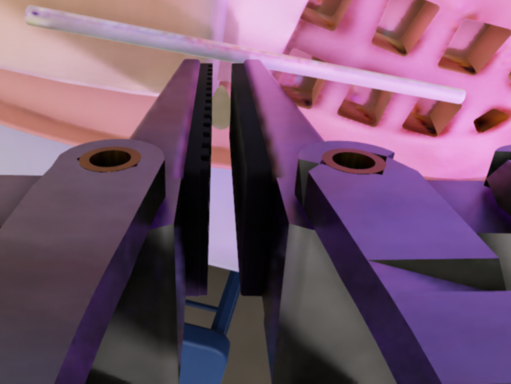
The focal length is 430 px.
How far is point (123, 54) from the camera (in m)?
0.129
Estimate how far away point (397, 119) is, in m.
0.128
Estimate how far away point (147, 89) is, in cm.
13.4
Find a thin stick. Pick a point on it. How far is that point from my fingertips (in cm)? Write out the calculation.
Where the fingertips would meet: at (221, 103), depth ≈ 11.1 cm
Thin stick: at (427, 88), depth ≈ 11.6 cm
Forward = object depth - fingertip depth = 11.6 - 11.1 = 0.5 cm
Right of the fingertips ≈ 5.5 cm
Down from the fingertips ≈ -0.5 cm
Total distance = √(forward² + right² + down²) = √(0.5² + 5.5² + (-0.5)²) = 5.5 cm
